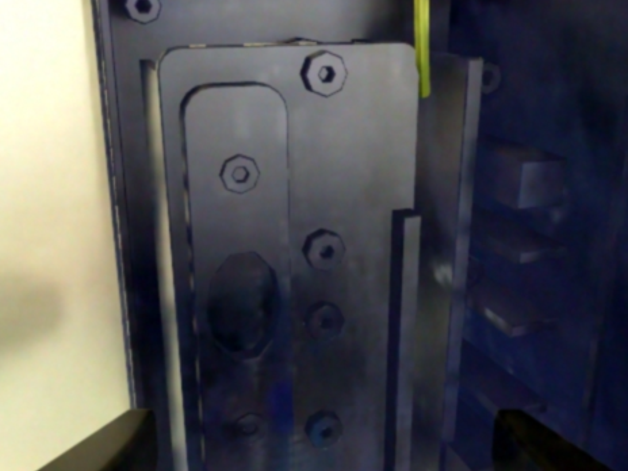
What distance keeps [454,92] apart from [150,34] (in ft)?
0.20

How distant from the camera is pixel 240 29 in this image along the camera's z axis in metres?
0.14

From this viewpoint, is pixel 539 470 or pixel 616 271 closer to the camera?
pixel 539 470

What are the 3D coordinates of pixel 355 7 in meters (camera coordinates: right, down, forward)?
(0.009, -0.049, 0.149)

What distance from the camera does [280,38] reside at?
5.75 inches

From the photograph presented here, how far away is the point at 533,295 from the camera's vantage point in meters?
0.14

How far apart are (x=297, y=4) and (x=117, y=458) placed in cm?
9.5

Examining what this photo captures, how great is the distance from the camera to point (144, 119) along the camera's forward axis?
0.14m

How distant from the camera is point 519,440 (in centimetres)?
10.3

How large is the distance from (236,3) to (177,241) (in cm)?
5.2

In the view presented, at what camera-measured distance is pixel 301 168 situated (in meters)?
0.13

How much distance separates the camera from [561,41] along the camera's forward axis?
126 millimetres

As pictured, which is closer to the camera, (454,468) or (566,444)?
(566,444)

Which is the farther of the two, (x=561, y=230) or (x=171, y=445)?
(x=171, y=445)

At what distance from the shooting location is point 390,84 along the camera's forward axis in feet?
0.42

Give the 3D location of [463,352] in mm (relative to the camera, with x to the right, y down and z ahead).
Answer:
(35, 27, 161)

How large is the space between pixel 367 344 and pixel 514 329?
0.099ft
